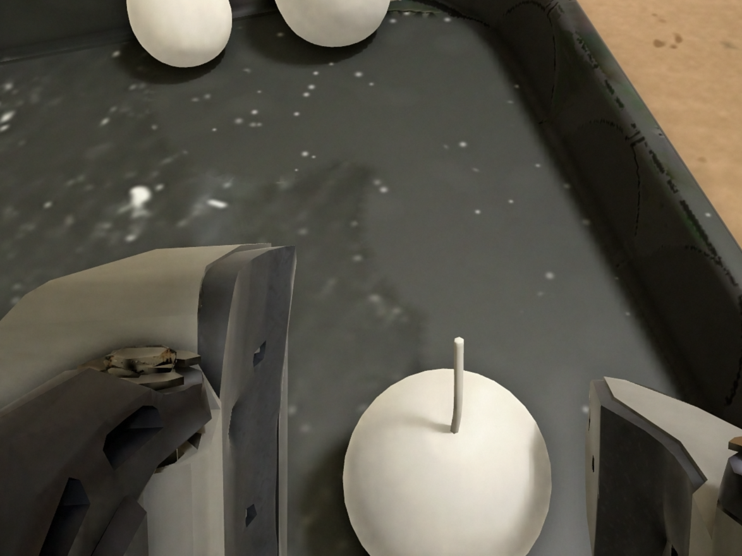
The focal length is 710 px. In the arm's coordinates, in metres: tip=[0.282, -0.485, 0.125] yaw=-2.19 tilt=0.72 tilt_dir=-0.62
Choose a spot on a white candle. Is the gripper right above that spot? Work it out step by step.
White candle: pixel (182, 31)
Spot straight below the gripper: (434, 467)
Gap right in the image ≈ -0.058 m
Gap up in the image ≈ 0.099 m
Image right, in the arm's axes = (cos(yaw), sin(yaw)) = (cos(-2.19), sin(-2.19)) = (-0.580, -0.814)
Image up, in the arm's axes = (-sin(yaw), cos(yaw)) = (0.814, -0.580)
Move = gap right × image right + gap up × image up = -0.058 × (-0.580, -0.814) + 0.099 × (0.814, -0.580) = (0.114, -0.010) m
New position = tip + move = (0.282, -0.485) + (0.114, -0.010) = (0.396, -0.495) m
Length of the move = √(0.114² + (-0.010)²) = 0.114 m
Lined up (within 0.02 m)? 0.114 ≥ 0.02, so no
